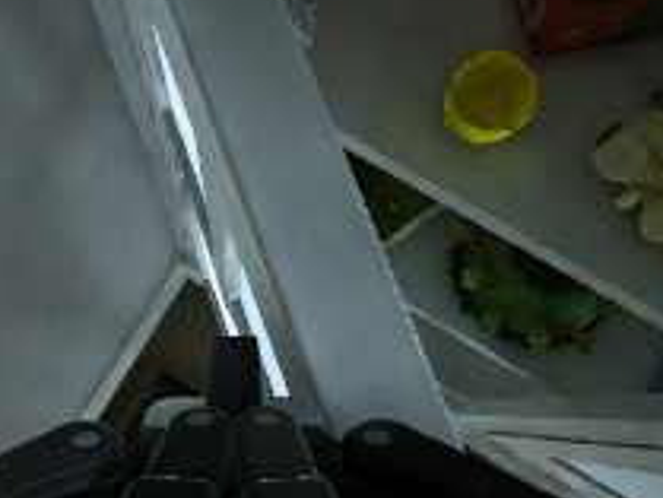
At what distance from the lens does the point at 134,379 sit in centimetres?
102.8

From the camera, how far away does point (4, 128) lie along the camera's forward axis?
36.5cm

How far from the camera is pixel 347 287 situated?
133mm

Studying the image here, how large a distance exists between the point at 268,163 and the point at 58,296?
527 millimetres

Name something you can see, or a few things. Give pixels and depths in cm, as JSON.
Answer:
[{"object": "yellow cup", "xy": [471, 106], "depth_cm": 46.3}, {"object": "toy rabbit", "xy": [648, 179], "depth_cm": 42.6}]

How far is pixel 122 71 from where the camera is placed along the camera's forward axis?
465 mm

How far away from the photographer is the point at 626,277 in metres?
0.454

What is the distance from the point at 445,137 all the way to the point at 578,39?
0.368ft

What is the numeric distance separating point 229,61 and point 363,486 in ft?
0.316

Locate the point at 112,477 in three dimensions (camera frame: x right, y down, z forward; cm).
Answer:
(-3.6, 3.7, 9.2)

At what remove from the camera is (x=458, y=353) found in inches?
40.04

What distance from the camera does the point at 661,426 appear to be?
0.555 meters

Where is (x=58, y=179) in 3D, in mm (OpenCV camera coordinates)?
(-218, -55, 465)

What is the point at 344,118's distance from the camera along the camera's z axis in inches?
17.84
